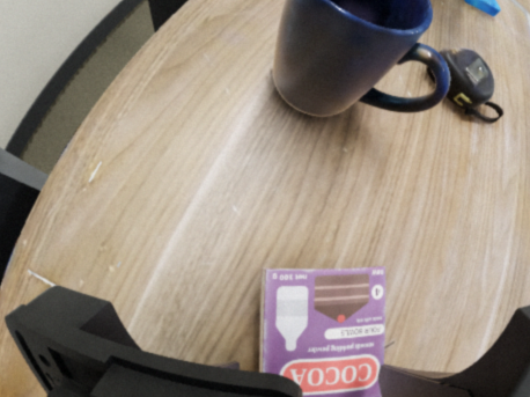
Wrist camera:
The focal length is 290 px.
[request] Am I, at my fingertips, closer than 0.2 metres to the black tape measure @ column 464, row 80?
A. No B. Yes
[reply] A
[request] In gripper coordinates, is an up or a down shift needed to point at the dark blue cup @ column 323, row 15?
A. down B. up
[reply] B
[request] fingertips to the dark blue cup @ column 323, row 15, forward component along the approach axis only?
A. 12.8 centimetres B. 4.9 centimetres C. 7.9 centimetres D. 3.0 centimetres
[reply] D
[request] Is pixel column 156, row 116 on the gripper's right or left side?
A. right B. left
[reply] B
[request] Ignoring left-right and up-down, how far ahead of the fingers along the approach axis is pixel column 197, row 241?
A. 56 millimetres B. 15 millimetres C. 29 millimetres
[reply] A
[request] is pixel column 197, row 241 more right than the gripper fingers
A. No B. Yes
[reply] A
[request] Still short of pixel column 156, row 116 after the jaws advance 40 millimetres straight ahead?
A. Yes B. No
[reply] A
